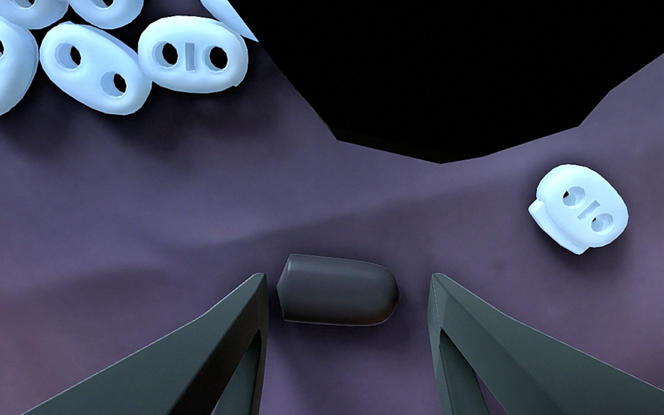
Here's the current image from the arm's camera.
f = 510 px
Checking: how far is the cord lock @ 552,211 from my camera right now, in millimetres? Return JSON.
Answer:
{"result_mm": 118}
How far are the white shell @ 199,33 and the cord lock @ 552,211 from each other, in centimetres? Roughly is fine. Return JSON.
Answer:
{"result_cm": 9}
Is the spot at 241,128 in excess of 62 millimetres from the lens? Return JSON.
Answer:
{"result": true}
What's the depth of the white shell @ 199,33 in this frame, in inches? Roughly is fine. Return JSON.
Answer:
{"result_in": 4}
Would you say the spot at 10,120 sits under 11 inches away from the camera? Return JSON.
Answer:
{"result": true}
